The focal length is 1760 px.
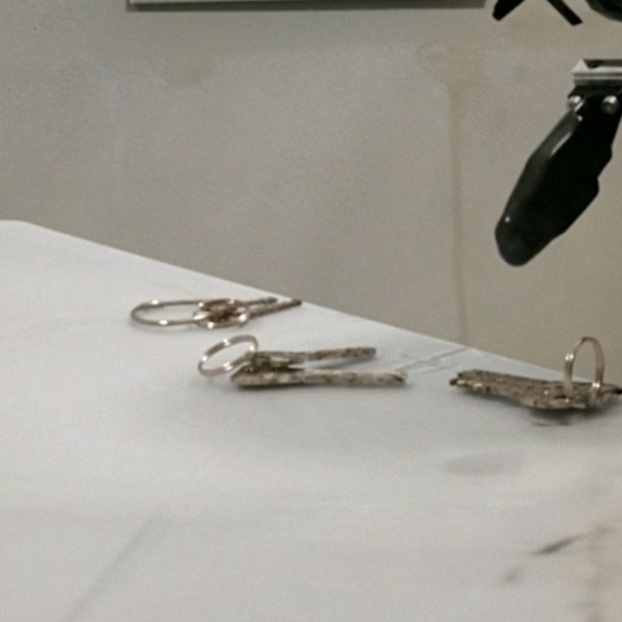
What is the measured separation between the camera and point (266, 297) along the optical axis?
772 mm

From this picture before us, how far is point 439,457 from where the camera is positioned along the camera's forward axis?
1.674 ft

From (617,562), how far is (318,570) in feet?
0.23

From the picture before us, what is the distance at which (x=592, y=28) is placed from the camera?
1.42m

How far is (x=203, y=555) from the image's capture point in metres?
0.43

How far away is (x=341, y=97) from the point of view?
1301 millimetres

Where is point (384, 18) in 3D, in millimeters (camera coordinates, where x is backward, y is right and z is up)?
(-1311, 55, 217)

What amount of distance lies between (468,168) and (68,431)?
2.807 ft

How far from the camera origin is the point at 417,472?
0.50 metres

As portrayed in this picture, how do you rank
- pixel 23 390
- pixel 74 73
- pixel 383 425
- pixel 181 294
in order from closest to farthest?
1. pixel 383 425
2. pixel 23 390
3. pixel 181 294
4. pixel 74 73

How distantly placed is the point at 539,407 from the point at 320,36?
0.76 meters

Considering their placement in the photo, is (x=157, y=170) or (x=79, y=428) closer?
(x=79, y=428)

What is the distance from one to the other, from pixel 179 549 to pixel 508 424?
0.15 metres

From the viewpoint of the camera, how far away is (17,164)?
117.2cm

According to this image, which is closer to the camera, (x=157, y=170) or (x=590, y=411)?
(x=590, y=411)

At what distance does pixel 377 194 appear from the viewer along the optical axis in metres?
1.33

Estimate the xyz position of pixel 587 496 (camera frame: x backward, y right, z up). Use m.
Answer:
(-0.468, 0.073, -0.049)
